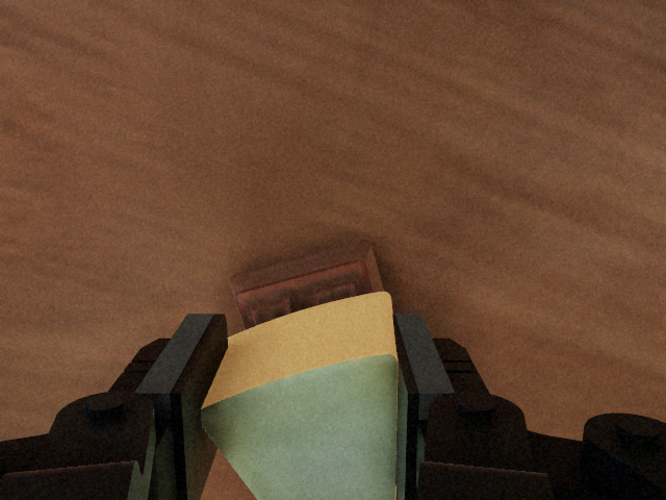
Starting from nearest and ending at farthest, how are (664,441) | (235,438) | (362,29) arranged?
(664,441)
(235,438)
(362,29)

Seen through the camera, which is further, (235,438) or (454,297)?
(454,297)

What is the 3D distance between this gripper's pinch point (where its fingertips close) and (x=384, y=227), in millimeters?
41

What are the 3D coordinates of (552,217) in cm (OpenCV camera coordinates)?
(4.9, -0.7, 14.8)

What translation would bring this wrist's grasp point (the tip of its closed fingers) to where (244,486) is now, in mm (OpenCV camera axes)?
(-17, 36, 40)

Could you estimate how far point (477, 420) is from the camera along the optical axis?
0.271ft

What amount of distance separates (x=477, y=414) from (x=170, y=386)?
0.043m

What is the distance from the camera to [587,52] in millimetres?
139

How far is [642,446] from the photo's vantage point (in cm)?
7.7

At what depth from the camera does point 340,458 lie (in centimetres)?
10.8

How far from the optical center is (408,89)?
141 mm

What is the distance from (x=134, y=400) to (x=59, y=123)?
0.263 ft

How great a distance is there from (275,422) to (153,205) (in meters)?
0.064

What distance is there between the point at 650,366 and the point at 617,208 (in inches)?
1.55

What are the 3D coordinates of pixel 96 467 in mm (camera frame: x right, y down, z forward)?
(-23, 21, 64)

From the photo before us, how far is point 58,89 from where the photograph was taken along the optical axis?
0.465ft

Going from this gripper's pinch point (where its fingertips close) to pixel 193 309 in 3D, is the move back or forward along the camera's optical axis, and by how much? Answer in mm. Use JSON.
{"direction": "forward", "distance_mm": 29}

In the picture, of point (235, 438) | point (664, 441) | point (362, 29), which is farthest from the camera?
point (362, 29)

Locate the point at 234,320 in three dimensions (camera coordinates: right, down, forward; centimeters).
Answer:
(-2.3, 1.6, 15.4)

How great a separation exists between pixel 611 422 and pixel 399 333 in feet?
0.132

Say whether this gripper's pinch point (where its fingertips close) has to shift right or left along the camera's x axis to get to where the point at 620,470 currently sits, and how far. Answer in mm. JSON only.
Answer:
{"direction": "right", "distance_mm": 37}

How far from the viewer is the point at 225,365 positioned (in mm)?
121

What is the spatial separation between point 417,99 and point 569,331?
0.064 metres

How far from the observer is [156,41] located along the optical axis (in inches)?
5.49

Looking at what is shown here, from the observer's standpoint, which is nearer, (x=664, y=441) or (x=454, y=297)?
(x=664, y=441)

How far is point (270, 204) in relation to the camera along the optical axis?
0.148 metres

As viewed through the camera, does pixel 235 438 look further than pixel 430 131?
No
